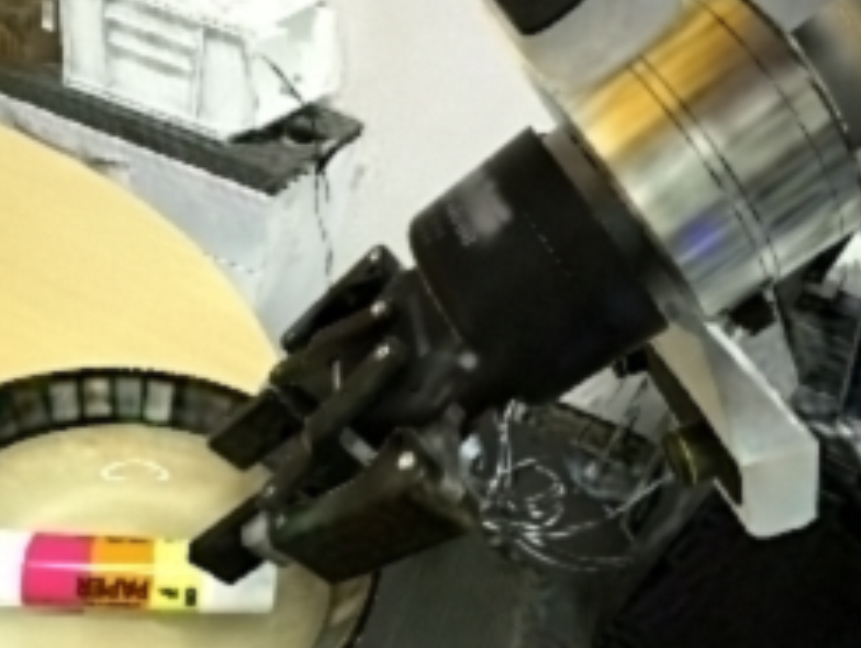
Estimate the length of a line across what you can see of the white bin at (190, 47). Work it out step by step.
Physical span: about 52.7 cm
Edges: (63, 49), (336, 49)
Apparent span = 336 - 63 = 273 px
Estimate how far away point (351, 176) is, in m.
1.607
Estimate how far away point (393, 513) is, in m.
0.188
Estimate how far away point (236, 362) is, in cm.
47.5
